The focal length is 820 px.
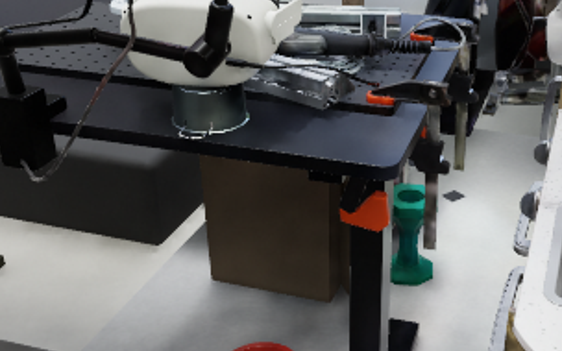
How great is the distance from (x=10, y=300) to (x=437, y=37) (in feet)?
3.93

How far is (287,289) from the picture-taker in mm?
1912

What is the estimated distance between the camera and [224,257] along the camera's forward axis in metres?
1.94

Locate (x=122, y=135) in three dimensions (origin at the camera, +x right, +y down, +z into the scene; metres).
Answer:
(-0.190, -0.047, 1.047)

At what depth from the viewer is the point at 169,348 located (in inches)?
69.78

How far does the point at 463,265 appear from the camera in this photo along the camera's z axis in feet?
6.57

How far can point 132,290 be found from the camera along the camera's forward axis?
196.8 centimetres

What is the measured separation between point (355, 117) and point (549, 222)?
0.986 feet

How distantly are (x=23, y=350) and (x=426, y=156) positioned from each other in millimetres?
613

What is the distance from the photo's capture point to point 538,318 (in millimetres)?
893

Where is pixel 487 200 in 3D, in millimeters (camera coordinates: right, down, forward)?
(584, 69, 2288)

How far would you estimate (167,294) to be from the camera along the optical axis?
1.95m

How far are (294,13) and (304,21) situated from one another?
270mm

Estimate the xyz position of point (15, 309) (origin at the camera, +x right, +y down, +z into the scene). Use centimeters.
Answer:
(-58.6, 30.2, 192.4)

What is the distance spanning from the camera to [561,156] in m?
1.26

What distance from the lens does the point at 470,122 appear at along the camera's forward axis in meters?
2.75
